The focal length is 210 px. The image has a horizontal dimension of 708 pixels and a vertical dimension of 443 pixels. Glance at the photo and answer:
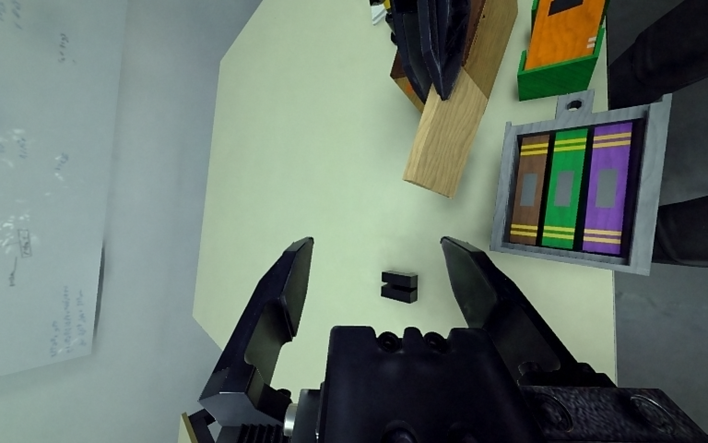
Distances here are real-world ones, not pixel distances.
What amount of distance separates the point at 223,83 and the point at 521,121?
46.00 inches

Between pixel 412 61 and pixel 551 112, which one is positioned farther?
pixel 551 112

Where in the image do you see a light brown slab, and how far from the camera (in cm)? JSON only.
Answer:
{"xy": [438, 165], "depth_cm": 14.9}

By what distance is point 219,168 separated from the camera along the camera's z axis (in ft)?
2.834

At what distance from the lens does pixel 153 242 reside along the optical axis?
115.9 centimetres

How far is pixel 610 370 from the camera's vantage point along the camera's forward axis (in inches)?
6.72

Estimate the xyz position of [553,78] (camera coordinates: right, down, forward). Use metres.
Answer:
(0.179, -0.128, 0.188)

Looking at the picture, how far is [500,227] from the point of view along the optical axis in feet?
0.526

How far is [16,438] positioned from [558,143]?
6.313 feet

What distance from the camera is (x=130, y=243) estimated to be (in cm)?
109.3

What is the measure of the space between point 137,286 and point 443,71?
161.9 cm

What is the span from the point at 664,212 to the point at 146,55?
1974 mm

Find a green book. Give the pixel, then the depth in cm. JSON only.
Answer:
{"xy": [560, 212], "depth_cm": 14.9}

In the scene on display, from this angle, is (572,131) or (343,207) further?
(343,207)

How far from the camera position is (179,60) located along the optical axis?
1.243 metres

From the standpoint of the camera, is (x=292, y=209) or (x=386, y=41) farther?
(x=292, y=209)

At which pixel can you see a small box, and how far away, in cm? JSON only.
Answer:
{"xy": [582, 67], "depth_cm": 17.1}

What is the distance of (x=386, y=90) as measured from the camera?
344 mm

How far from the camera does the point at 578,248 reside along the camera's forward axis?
0.152 metres

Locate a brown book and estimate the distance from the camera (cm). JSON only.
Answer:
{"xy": [518, 234], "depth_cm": 16.3}

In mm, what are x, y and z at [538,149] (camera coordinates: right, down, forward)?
(141, -55, 160)

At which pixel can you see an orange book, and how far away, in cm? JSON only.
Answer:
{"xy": [548, 41], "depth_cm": 18.1}
